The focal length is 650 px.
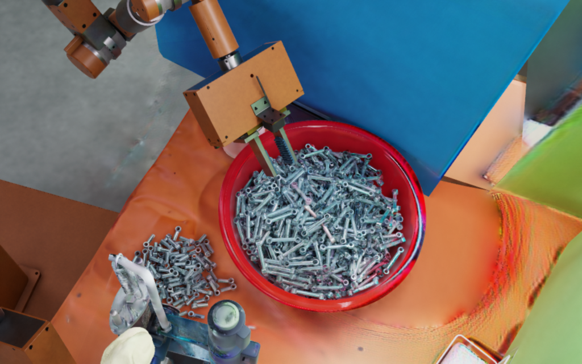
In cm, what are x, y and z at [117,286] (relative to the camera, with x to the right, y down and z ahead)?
(-28.8, 17.5, 108.5)

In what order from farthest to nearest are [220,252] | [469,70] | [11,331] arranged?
1. [220,252]
2. [469,70]
3. [11,331]

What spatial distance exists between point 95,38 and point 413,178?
0.582 m

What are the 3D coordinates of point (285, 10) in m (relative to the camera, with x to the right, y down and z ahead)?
(-0.008, -0.265, 1.006)

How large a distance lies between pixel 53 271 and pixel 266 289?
0.722 m

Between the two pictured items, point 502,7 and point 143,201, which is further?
point 143,201

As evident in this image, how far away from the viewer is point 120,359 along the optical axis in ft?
1.952

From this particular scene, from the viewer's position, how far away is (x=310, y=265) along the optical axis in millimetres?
1066

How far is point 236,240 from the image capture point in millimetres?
1031

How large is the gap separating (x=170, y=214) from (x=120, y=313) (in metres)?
0.470

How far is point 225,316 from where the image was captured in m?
0.681

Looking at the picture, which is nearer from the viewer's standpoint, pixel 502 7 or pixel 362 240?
pixel 502 7

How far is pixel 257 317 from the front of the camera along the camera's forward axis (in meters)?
1.076

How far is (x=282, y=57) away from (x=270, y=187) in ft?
0.777

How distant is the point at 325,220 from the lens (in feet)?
3.392

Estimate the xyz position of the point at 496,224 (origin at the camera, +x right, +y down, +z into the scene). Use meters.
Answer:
(0.374, 0.077, 1.186)

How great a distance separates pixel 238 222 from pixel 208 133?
18.9 centimetres

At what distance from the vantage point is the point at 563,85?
93.1 centimetres

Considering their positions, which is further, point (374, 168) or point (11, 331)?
point (374, 168)

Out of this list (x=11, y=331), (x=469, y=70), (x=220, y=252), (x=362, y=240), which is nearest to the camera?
(x=11, y=331)

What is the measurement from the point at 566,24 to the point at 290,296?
0.540 metres

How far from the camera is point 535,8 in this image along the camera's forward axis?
2.512 feet

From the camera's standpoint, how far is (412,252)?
1.038 meters
